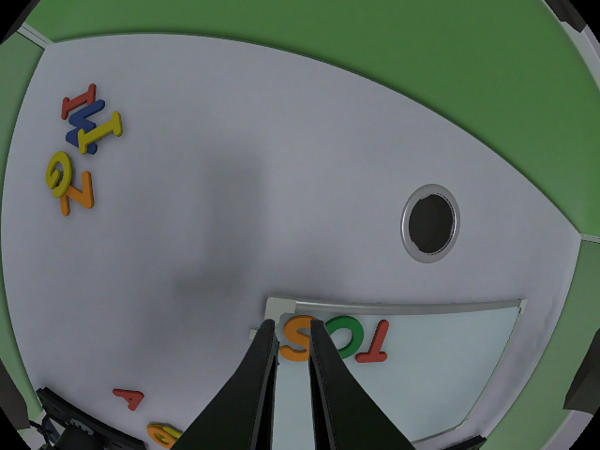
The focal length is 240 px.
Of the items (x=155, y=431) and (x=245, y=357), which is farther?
(x=155, y=431)

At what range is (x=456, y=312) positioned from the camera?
19.6cm

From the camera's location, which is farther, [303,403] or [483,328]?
[483,328]

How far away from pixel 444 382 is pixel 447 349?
58 mm

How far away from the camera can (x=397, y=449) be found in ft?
0.104

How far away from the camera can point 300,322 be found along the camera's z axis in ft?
0.563

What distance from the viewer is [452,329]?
0.657 ft

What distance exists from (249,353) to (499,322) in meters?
0.316

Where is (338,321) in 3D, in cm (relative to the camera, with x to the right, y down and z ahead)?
(3.0, 7.4, 17.5)

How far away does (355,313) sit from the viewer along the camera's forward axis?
179 millimetres

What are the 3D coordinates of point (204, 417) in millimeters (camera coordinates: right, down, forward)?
(-22, 45, 40)

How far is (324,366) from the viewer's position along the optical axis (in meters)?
0.063

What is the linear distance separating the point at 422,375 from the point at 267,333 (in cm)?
22.7

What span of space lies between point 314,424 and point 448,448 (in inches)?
18.80

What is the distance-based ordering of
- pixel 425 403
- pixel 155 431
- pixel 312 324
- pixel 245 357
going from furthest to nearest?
pixel 425 403 > pixel 155 431 > pixel 312 324 > pixel 245 357

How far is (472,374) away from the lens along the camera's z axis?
220mm

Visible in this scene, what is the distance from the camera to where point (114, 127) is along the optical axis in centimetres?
13.9

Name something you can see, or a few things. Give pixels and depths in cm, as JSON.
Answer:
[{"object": "whiteboard", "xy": [437, 376], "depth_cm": 20.8}, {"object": "red letter", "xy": [136, 395], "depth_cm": 16.7}]
